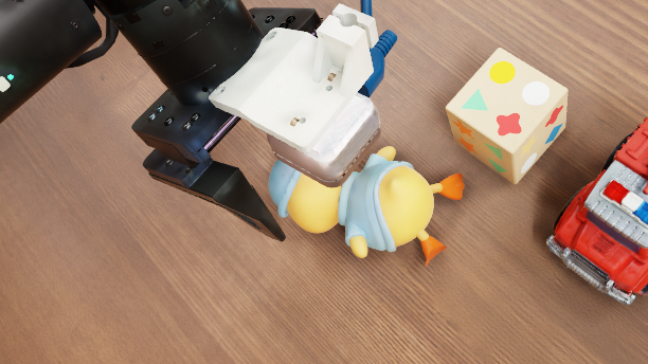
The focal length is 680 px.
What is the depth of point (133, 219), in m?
0.484
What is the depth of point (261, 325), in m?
0.434
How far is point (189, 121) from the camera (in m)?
0.331
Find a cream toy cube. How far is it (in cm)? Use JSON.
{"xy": [505, 138], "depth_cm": 38.1}
